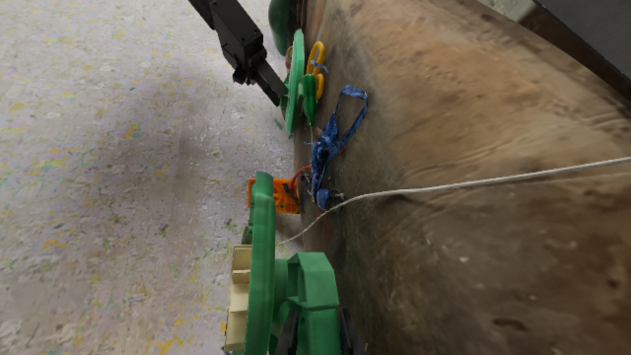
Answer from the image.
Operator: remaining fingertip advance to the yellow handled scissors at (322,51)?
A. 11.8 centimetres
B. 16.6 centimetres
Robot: A
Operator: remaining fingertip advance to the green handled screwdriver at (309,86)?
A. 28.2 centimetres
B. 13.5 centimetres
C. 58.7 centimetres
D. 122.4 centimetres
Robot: B
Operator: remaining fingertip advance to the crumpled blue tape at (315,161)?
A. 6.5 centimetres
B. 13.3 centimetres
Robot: B
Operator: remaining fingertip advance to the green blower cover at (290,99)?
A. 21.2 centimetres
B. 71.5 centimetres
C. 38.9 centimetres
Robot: A
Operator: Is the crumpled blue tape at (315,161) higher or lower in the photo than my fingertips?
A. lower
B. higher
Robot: B
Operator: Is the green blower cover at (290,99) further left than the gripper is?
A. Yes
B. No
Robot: A
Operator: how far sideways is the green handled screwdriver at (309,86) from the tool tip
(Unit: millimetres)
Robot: 12 millimetres to the left.
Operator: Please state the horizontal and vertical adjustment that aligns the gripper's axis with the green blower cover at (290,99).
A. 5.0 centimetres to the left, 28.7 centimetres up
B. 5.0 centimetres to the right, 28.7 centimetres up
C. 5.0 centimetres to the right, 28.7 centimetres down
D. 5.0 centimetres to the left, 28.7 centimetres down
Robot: A
